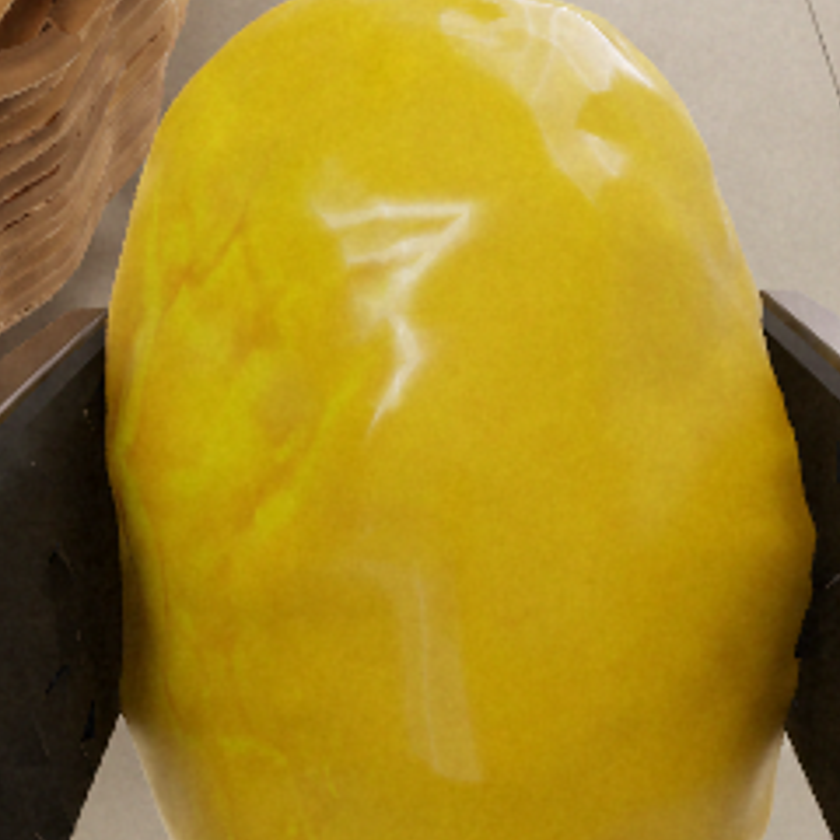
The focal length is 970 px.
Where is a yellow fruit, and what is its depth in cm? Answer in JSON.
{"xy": [355, 386], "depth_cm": 5.0}
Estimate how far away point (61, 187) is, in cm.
11.7
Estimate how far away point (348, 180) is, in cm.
5.1
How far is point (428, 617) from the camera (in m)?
0.048
